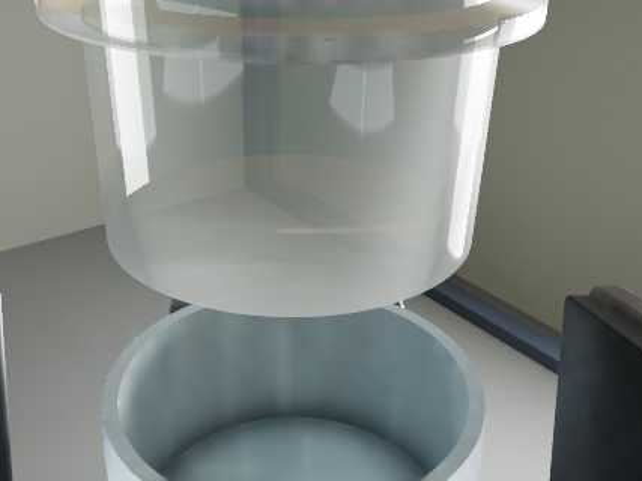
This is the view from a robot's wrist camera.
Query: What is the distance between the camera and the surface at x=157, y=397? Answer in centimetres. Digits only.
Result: 8.7
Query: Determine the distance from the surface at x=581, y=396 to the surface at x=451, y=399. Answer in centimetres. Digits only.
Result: 1.5
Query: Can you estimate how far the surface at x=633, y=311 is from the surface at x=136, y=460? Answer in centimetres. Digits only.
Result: 5.2
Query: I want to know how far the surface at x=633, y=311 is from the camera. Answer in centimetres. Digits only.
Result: 8.2
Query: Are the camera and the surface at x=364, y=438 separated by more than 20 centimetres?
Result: Nope.
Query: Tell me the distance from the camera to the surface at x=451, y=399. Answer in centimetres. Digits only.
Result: 8.3
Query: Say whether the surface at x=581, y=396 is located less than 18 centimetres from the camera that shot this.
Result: Yep.
